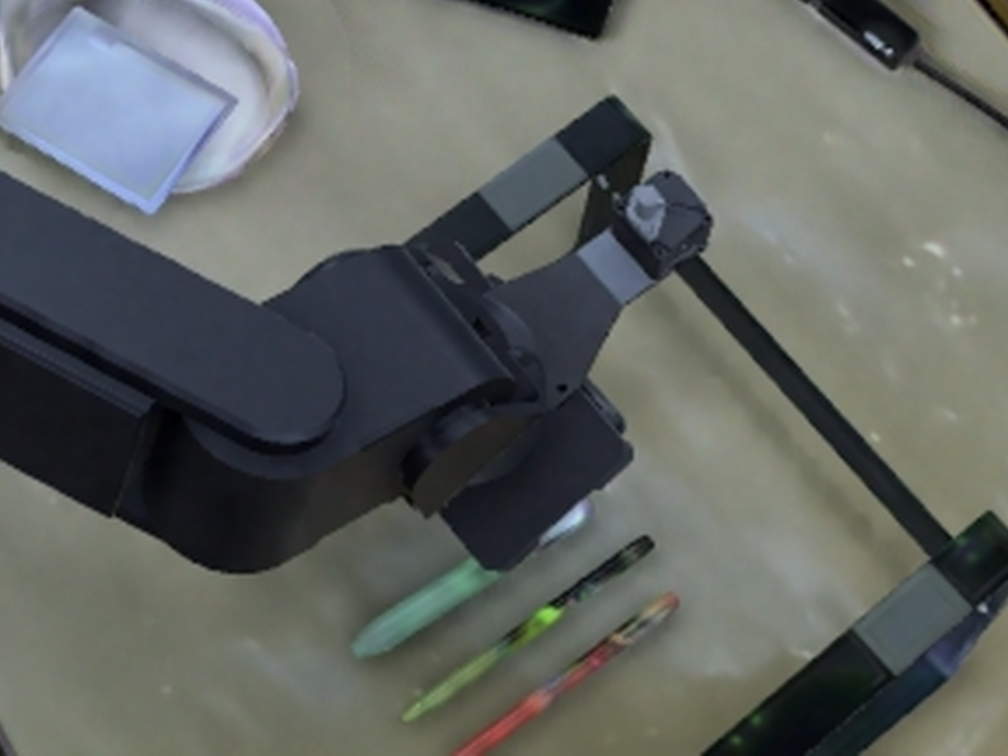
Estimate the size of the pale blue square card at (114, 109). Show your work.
Actual size ≈ 9.4 cm
Endpoints: (29, 59), (195, 157)
Apparent size = √((195 - 29)² + (157 - 59)²) = 193 px
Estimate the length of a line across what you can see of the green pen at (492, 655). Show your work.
Actual size ≈ 9.9 cm
Endpoints: (402, 720), (584, 589)
Apparent size = √((584 - 402)² + (720 - 589)²) = 224 px
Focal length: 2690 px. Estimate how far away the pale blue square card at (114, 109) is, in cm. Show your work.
Distance from the camera = focal length × actual size / apparent size = 2690 × 9.4 / 193 = 131.0 cm
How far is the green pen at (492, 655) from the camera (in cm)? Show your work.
Distance from the camera = focal length × actual size / apparent size = 2690 × 9.9 / 224 = 118.9 cm
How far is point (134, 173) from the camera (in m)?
1.260
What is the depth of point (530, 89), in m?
1.311
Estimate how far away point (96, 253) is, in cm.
80.8
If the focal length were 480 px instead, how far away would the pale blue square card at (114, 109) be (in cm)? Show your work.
Distance from the camera = focal length × actual size / apparent size = 480 × 9.4 / 193 = 23.4 cm
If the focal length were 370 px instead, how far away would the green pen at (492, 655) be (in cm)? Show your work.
Distance from the camera = focal length × actual size / apparent size = 370 × 9.9 / 224 = 16.4 cm
